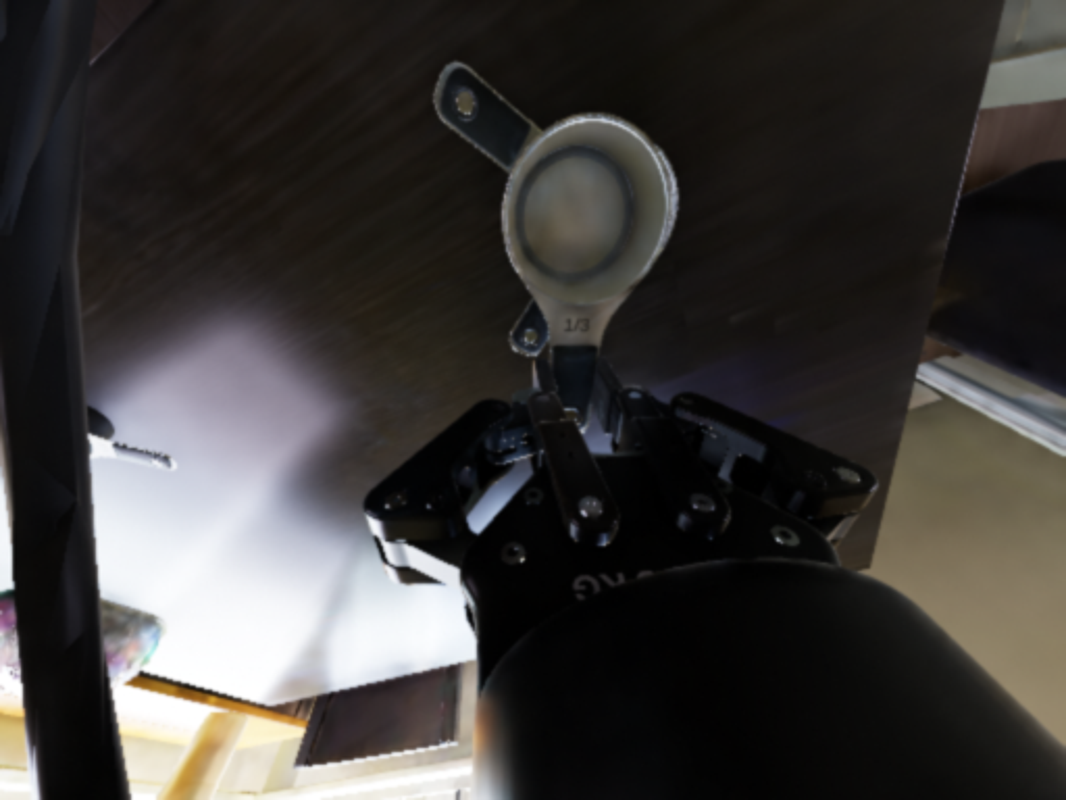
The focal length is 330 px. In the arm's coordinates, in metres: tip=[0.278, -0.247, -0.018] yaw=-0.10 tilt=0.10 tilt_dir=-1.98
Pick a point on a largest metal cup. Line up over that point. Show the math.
Largest metal cup: pixel (492, 123)
Going straight down, the gripper lands at: (555, 320)
Offset right in the image ≈ -0.038 m
Offset up in the image ≈ 0.105 m
Image right, in the arm's axes = (cos(yaw), sin(yaw)) = (cos(-0.10), sin(-0.10)) = (0.995, -0.100)
Image up, in the arm's axes = (-sin(yaw), cos(yaw)) = (0.100, 0.995)
Move = offset right × image right + offset up × image up = -0.038 × (0.995, -0.100) + 0.105 × (0.100, 0.995) = (-0.027, 0.108) m
Target = tip + move = (0.278, -0.247) + (-0.027, 0.108) = (0.251, -0.139) m
Length of the move = √((-0.027)² + 0.108²) = 0.111 m
Lined up before the move (within 0.02 m)? 0.111 ≥ 0.02, so no
